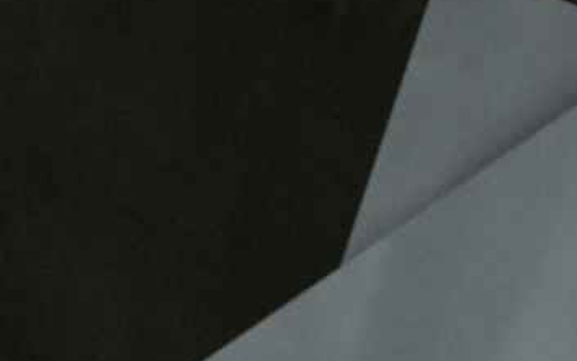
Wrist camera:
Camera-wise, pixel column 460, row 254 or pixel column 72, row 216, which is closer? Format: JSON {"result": "pixel column 460, row 254"}
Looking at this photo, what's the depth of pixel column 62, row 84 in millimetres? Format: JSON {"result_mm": 1506}
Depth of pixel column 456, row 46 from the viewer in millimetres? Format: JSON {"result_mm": 450}
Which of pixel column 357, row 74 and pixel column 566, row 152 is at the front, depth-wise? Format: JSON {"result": "pixel column 566, row 152"}
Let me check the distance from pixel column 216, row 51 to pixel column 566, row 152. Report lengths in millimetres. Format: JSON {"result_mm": 926}
